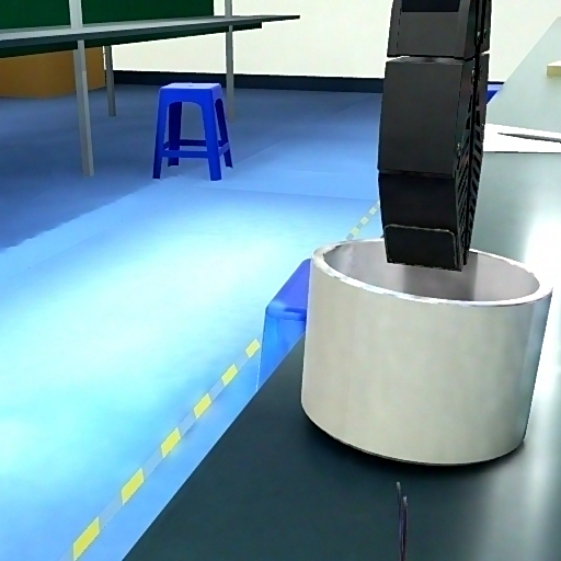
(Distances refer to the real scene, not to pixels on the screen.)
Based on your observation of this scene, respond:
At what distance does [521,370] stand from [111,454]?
4.989 feet

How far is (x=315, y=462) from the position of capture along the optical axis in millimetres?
306

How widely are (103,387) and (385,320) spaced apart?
180.0 cm

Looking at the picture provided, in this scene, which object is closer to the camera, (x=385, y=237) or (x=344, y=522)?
(x=344, y=522)

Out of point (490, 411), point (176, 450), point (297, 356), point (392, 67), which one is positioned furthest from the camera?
point (176, 450)

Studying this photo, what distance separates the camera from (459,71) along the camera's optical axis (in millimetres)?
256

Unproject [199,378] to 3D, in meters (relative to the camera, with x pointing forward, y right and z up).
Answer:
(2.047, -0.198, -0.242)

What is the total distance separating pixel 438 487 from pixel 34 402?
5.794 ft

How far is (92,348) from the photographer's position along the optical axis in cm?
221.8

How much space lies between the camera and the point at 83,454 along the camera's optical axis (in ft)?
5.62

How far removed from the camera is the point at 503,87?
1513 millimetres

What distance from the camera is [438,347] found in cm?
27.7

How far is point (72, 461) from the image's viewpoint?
5.527 ft

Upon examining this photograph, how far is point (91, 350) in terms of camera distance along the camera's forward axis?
87.07 inches

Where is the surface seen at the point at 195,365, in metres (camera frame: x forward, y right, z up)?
(2.119, -0.217, -0.217)

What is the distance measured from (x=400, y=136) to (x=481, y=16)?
0.176 feet

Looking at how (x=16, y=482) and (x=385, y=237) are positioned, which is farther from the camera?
(x=16, y=482)
